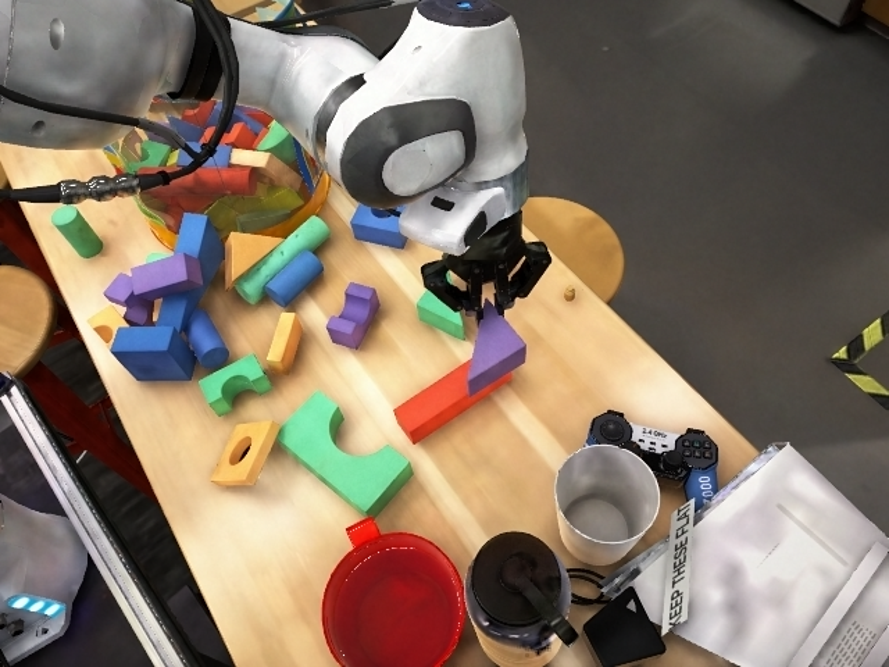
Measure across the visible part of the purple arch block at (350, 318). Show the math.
Actual size ≈ 8.5 cm
Edge pixels: (338, 344), (367, 286)
Size in the image = √((367 − 338)² + (344 − 286)²) = 65 px
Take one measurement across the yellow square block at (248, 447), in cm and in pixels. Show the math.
Actual size ≈ 7.9 cm
Edge pixels: (231, 484), (261, 421)
Size in the image = √((261 − 231)² + (484 − 421)²) = 70 px
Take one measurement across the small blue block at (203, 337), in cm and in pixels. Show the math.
Actual size ≈ 7.5 cm
Edge pixels: (191, 316), (219, 366)
Size in the image = √((219 − 191)² + (366 − 316)²) = 57 px
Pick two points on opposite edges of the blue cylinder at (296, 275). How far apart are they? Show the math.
Actual size ≈ 8.4 cm
Edge pixels: (272, 299), (316, 257)
Size in the image = √((316 − 272)² + (299 − 257)²) = 61 px
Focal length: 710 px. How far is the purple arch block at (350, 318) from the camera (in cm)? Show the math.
Depth = focal length × actual size ÷ size in the image = 710 × 8.5 ÷ 65 = 92.8 cm
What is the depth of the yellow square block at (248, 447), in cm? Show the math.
Depth = focal length × actual size ÷ size in the image = 710 × 7.9 ÷ 70 = 80.1 cm
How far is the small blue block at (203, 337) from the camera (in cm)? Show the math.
Depth = focal length × actual size ÷ size in the image = 710 × 7.5 ÷ 57 = 93.4 cm
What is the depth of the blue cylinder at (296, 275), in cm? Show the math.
Depth = focal length × actual size ÷ size in the image = 710 × 8.4 ÷ 61 = 97.8 cm
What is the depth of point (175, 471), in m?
0.863
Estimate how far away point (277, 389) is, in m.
0.912
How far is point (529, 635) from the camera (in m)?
0.568
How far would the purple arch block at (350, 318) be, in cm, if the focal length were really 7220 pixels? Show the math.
Depth = focal length × actual size ÷ size in the image = 7220 × 8.5 ÷ 65 = 944.2 cm
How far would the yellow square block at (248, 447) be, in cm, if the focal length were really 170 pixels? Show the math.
Depth = focal length × actual size ÷ size in the image = 170 × 7.9 ÷ 70 = 19.2 cm
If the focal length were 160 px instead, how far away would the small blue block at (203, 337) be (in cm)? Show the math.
Depth = focal length × actual size ÷ size in the image = 160 × 7.5 ÷ 57 = 21.1 cm
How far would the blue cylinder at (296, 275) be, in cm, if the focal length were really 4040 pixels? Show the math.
Depth = focal length × actual size ÷ size in the image = 4040 × 8.4 ÷ 61 = 556.3 cm
